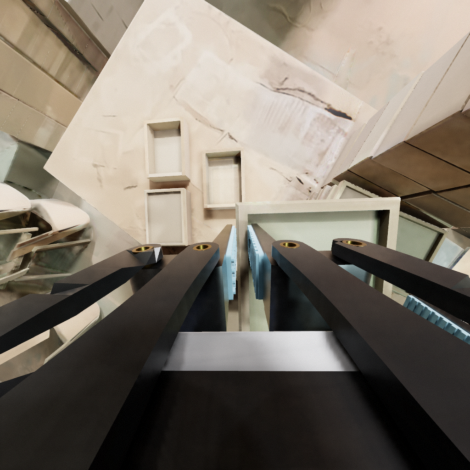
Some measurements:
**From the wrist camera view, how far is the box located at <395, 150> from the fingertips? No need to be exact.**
32 centimeters

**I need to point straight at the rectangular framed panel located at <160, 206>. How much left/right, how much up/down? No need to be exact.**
25 centimeters to the left, then 1 centimeter up

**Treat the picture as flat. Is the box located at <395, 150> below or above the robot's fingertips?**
above

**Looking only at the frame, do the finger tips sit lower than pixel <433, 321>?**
no

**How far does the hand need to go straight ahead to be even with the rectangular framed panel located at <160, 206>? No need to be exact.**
33 centimeters

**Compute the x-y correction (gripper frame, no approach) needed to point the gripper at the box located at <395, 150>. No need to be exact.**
25 centimeters to the right, 11 centimeters up

